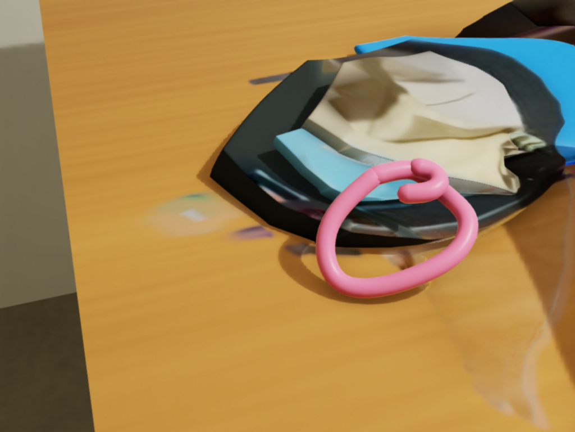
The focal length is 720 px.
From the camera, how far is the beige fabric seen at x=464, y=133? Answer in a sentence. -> The distance between the lens and the beige fabric seen at x=464, y=133 is 568 mm.
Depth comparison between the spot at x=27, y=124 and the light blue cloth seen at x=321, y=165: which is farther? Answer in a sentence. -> Of the spot at x=27, y=124 and the light blue cloth seen at x=321, y=165, the more distant from the viewpoint is the spot at x=27, y=124.
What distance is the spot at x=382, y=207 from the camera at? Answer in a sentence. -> The z-distance from the camera to the spot at x=382, y=207 is 506 mm.
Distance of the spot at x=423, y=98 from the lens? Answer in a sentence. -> The distance between the lens and the spot at x=423, y=98 is 596 mm.
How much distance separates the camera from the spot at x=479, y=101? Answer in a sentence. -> From the lens, the spot at x=479, y=101 is about 594 mm away.
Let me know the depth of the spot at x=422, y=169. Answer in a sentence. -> Along the camera's viewing axis, the spot at x=422, y=169 is 454 mm out.
